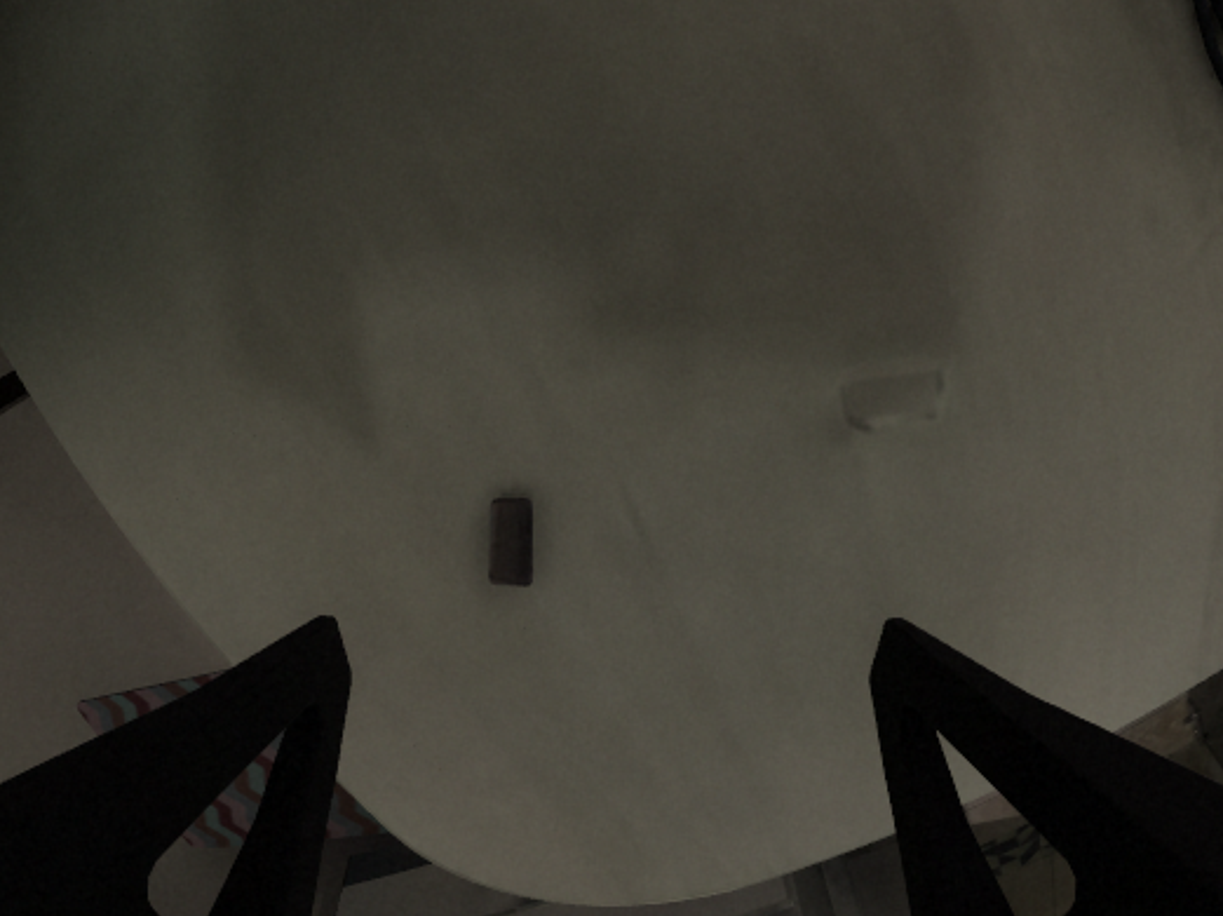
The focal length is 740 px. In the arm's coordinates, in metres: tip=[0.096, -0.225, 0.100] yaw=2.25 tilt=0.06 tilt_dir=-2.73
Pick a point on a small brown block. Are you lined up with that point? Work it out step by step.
Small brown block: pixel (508, 522)
Spot straight below the gripper: (607, 530)
Offset right in the image ≈ -0.020 m
Offset up in the image ≈ 0.004 m
Image right, in the arm's axes = (cos(yaw), sin(yaw)) = (cos(2.25), sin(2.25)) = (-0.628, 0.778)
Image up, in the arm's axes = (-sin(yaw), cos(yaw)) = (-0.778, -0.628)
Move = offset right * image right + offset up * image up = -0.020 * (-0.628, 0.778) + 0.004 * (-0.778, -0.628) = (0.009, -0.018) m
Goal = tip + move = (0.096, -0.225) + (0.009, -0.018) = (0.105, -0.243) m
Distance to move = sqrt(0.009^2 + (-0.018)^2) = 0.02012 m
Lined up (within 0.02 m)? 0.02012 >= 0.02, so no
